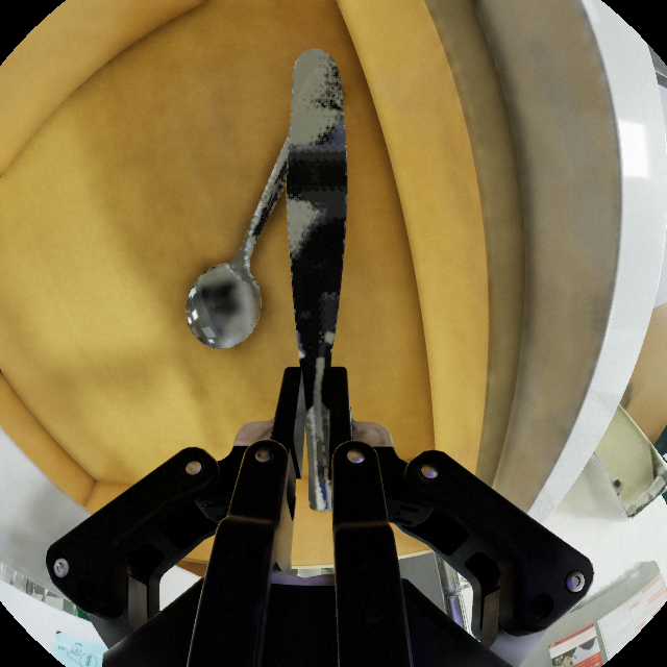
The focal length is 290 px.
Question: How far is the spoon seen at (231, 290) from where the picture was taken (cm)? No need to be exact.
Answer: 16 cm

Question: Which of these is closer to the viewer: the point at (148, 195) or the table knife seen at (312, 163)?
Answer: the table knife seen at (312, 163)

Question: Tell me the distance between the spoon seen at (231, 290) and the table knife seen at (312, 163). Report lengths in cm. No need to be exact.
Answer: 10 cm

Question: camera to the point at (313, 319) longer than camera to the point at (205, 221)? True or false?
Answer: false

